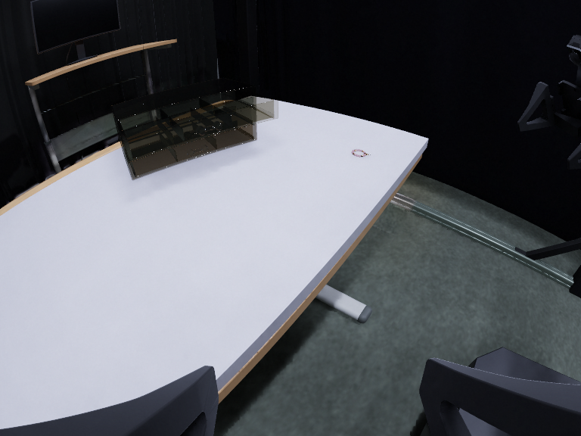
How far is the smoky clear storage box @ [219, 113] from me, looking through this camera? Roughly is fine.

15 in

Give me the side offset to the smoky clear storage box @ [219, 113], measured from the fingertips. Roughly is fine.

4 in to the left

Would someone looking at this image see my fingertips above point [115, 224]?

no

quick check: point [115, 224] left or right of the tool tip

left

